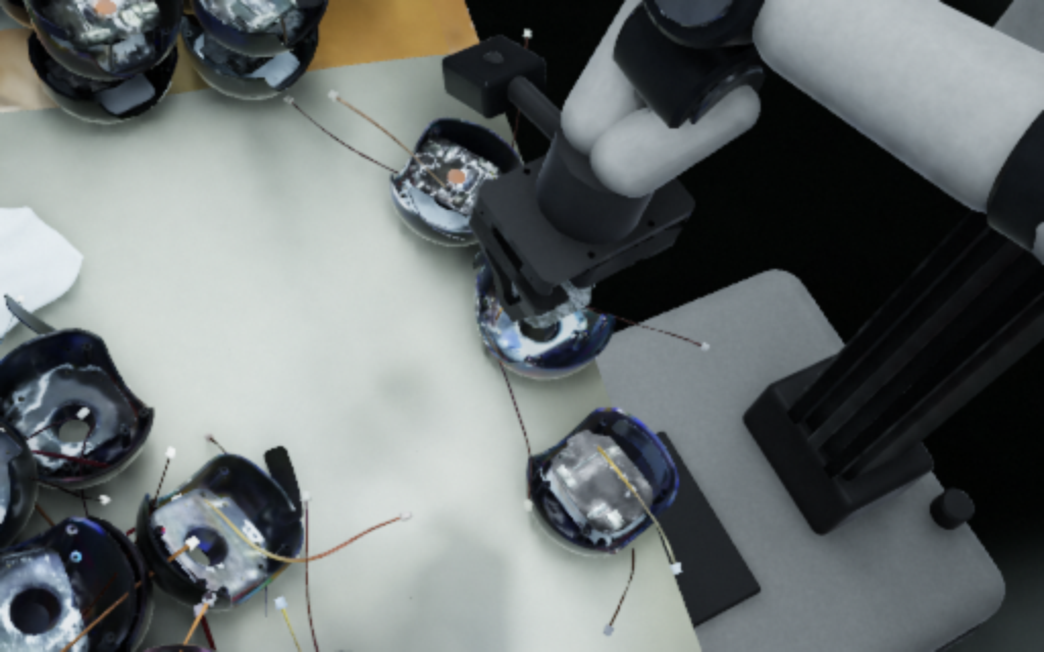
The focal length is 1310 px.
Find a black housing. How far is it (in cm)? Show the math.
Pixel: (270, 536)
Opposite edges: (138, 508), (303, 540)
Size in pixels = √((303 − 138)² + (540 − 508)²) = 168 px
Real size ≈ 8.8 cm
Distance = focal length × real size / size in pixels = 1310 × 8.8 / 168 = 68.6 cm
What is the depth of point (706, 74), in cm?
57.3
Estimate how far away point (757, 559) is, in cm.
138.3
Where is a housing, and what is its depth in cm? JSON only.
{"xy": [19, 451], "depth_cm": 65.4}
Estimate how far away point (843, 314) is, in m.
1.81
